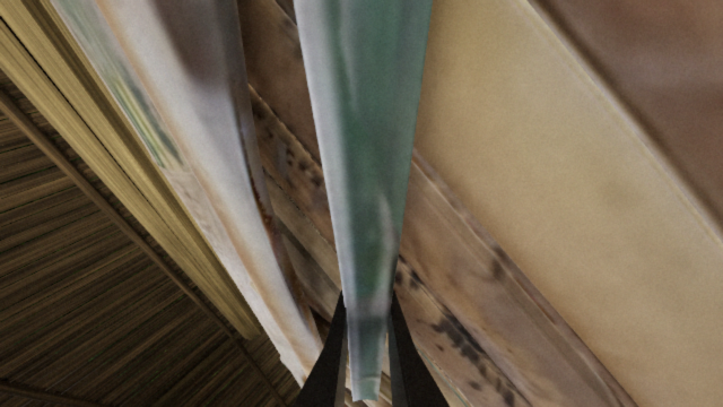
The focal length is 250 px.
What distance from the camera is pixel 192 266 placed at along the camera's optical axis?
1404 mm

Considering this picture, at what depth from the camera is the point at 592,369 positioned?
0.093m

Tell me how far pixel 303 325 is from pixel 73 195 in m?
1.895

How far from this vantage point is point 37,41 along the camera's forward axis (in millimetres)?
671

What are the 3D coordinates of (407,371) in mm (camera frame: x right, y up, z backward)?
(16, -59, -87)

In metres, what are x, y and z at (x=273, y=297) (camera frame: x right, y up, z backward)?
(-0.052, -0.056, -0.147)

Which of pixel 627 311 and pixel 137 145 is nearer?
pixel 627 311

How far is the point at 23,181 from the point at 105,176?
66.8 cm

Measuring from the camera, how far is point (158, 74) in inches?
2.60

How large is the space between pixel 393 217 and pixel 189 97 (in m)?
0.066

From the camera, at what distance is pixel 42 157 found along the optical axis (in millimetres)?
1189

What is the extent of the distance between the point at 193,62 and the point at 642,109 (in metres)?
0.097

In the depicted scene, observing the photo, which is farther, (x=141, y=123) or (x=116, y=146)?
(x=116, y=146)

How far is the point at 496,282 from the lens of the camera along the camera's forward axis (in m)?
0.087

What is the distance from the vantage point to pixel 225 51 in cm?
6.2

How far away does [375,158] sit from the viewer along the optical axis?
0.064 m

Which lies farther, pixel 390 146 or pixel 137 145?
pixel 137 145
